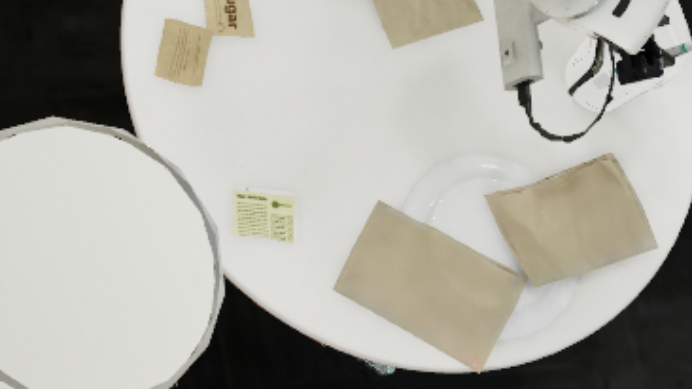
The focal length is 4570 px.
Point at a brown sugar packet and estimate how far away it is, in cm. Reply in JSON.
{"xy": [222, 2], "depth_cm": 437.8}
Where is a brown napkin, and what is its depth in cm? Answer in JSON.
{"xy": [571, 227], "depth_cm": 444.1}
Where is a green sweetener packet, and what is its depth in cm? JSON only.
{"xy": [275, 216], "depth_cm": 432.0}
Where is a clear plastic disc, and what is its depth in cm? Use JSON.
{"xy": [450, 210], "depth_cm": 438.8}
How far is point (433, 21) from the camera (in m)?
4.468
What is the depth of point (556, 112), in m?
4.490
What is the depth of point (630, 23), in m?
4.202
